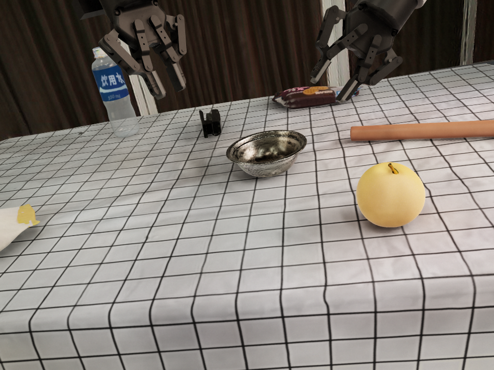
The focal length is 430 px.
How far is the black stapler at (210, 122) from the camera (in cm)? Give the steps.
Physical size ≈ 4.2 cm
Edge pixels: (201, 124), (220, 121)
Size in the image = √((220 - 201)² + (124 - 121)²) = 19 px
Distance = focal length × physical size / size in the image = 430 × 4.2 / 19 = 95.1 cm
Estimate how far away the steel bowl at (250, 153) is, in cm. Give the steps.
Physical size ≈ 11.8 cm
Edge pixels: (234, 162), (306, 144)
Size in the image = √((306 - 234)² + (162 - 144)²) = 74 px
Distance = focal length × physical size / size in the image = 430 × 11.8 / 74 = 68.6 cm
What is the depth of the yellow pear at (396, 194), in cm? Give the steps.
Physical size ≈ 7.7 cm
Edge pixels: (356, 194), (425, 194)
Size in the image = 425 - 356 = 69 px
Distance = focal length × physical size / size in the image = 430 × 7.7 / 69 = 48.0 cm
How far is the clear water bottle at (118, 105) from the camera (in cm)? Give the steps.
Physical size ≈ 18.1 cm
Edge pixels: (102, 57), (129, 136)
Size in the image = √((129 - 102)² + (136 - 57)²) = 83 px
Distance = focal length × physical size / size in the image = 430 × 18.1 / 83 = 93.8 cm
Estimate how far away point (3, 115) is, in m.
1.159
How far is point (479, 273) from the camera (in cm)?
42.7
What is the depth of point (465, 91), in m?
0.871
